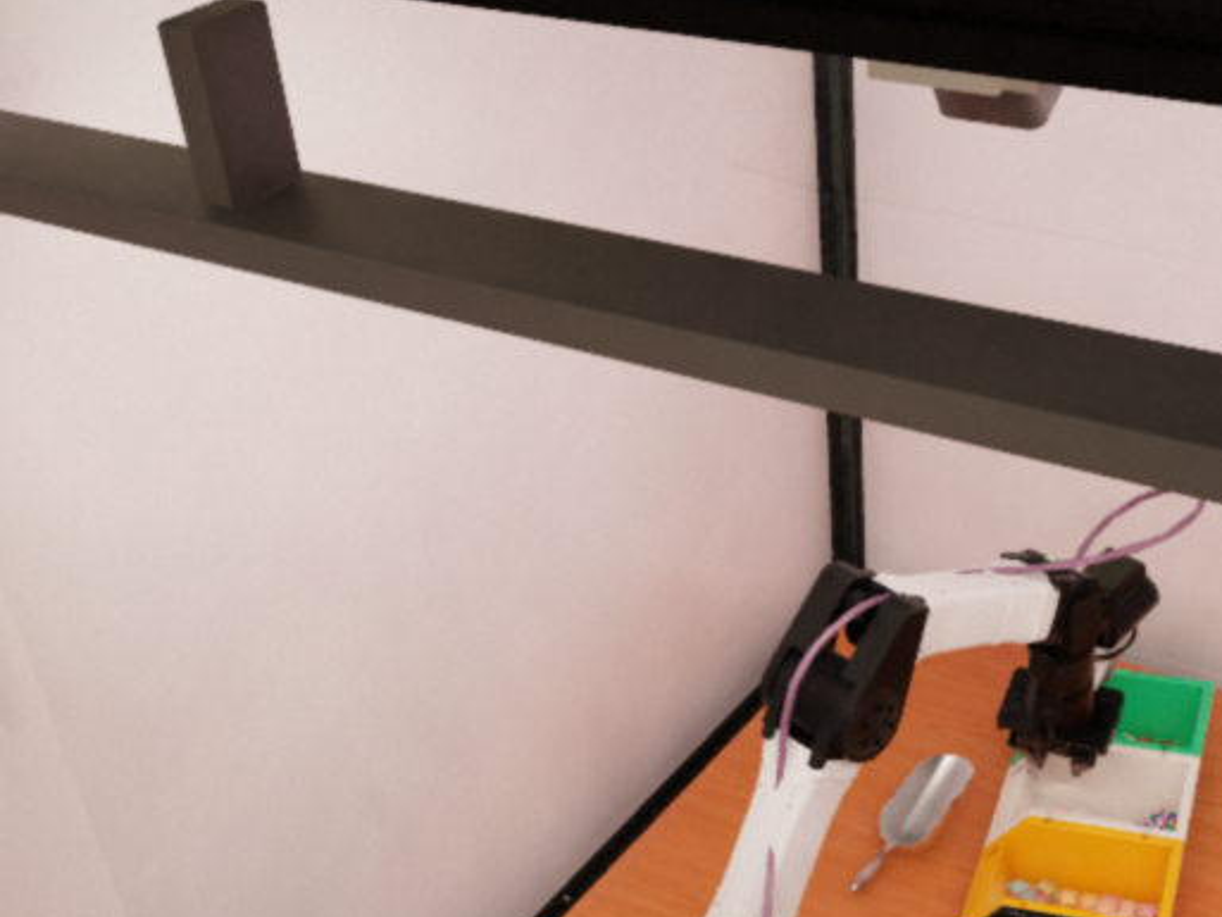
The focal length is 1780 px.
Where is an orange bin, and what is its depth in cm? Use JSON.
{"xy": [1092, 858], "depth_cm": 161.5}
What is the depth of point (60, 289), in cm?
106.9
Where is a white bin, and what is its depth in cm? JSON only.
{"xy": [1139, 770], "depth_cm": 169.3}
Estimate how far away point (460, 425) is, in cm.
143.3
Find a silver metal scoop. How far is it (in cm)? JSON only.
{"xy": [927, 796], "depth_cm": 173.3}
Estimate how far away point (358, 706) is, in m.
1.419
